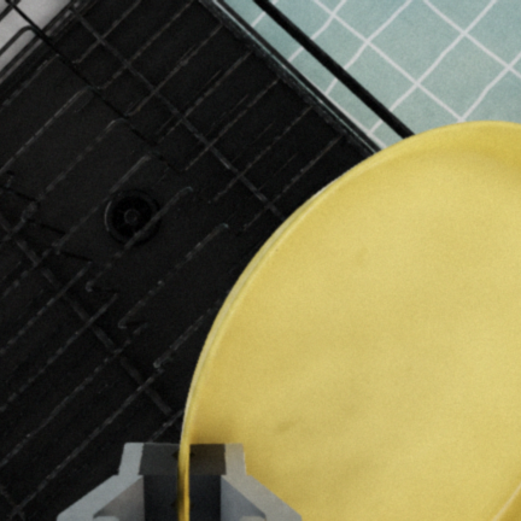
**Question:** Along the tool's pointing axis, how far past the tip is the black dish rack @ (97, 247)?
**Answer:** Roughly 29.2cm ahead of the tips.

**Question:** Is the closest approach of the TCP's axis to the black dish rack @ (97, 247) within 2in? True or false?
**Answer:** False

